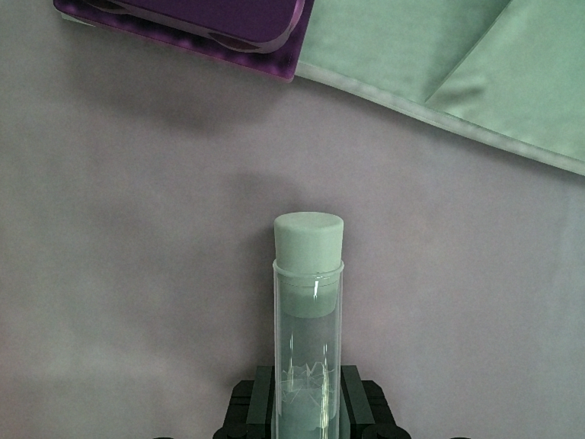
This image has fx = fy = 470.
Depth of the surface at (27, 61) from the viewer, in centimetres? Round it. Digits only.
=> 14
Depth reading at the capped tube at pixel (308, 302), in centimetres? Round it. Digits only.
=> 13
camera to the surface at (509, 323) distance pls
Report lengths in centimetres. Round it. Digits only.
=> 16
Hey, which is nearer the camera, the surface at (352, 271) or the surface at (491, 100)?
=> surface at (491, 100)
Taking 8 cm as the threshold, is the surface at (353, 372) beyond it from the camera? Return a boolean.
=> True
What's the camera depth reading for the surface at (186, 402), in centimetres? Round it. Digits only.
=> 17
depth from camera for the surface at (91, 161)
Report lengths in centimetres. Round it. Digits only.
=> 15
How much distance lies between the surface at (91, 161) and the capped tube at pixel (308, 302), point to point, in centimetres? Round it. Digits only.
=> 8
